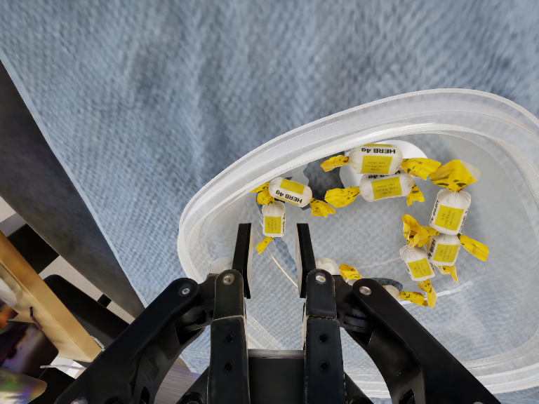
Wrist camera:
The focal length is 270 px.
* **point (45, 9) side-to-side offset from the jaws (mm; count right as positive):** -119
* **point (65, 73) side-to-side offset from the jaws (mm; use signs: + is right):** -122
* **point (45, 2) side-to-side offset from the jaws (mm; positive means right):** -118
